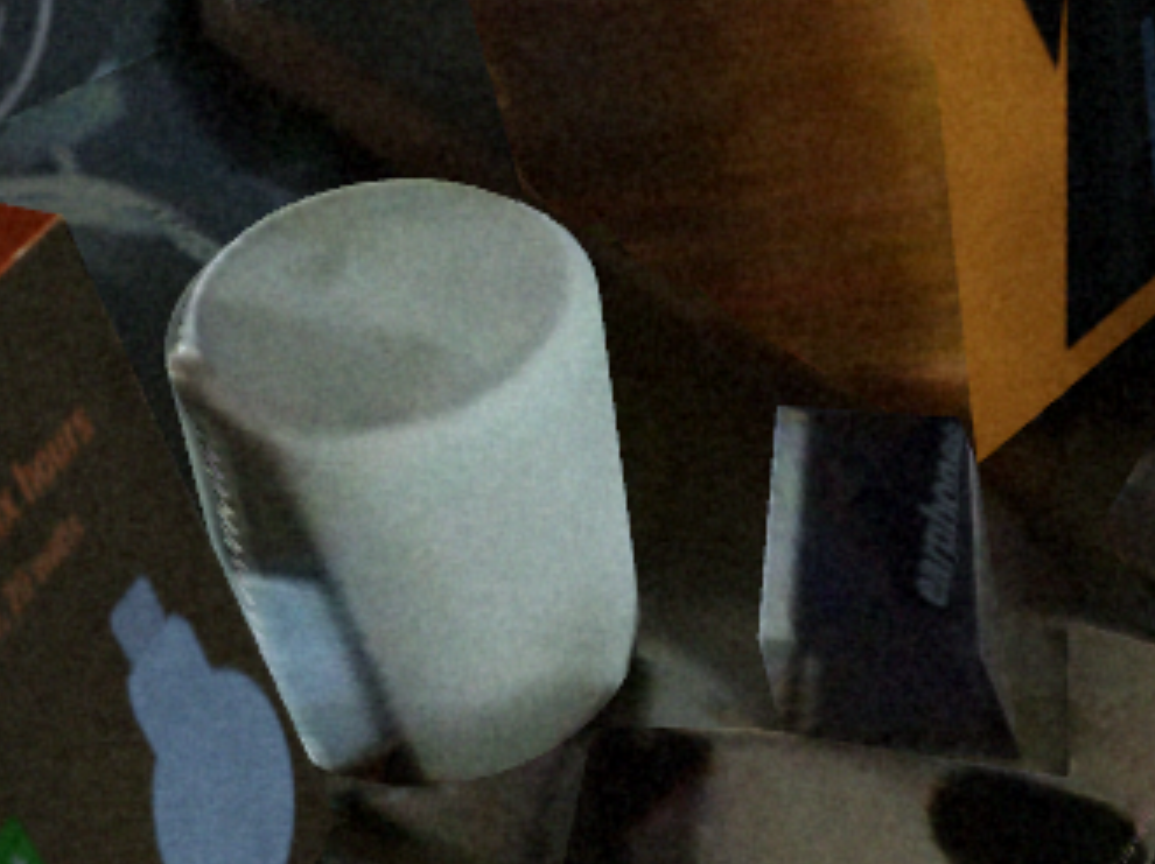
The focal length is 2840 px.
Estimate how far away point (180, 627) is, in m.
0.586
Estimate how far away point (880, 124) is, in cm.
65.1
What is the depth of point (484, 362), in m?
0.564
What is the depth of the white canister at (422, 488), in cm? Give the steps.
Real size: about 13.0 cm
Edge pixels: (347, 185), (493, 772)
Apparent size = sqrt((493 - 347)^2 + (772 - 185)^2) = 605 px
Distance from the camera = focal length * real size / apparent size = 2840 * 13.0 / 605 = 61.0 cm
